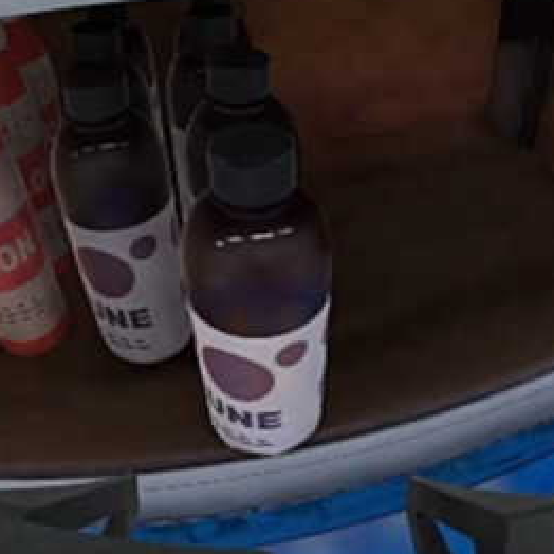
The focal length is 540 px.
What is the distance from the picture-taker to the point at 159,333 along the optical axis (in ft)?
1.100

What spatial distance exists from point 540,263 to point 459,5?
0.280 m

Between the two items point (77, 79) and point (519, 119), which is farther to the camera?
point (519, 119)

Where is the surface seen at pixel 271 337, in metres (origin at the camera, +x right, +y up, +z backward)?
(-0.002, -0.025, -0.223)

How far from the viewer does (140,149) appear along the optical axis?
256 mm

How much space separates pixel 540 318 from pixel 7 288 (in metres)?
0.365

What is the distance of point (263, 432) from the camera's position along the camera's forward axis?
281 mm

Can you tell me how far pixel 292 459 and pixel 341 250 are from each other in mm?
191

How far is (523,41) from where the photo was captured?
1.559 ft

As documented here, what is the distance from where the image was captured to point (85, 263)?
11.56 inches

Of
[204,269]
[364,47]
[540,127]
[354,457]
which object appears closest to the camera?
[204,269]

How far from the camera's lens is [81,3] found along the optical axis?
99 millimetres

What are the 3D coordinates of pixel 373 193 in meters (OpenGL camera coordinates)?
(0.089, 0.076, -0.493)

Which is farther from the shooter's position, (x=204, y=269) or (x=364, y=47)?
(x=364, y=47)

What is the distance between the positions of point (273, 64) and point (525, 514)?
1.544 feet

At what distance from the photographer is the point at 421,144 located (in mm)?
552

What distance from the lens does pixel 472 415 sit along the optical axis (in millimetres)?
324
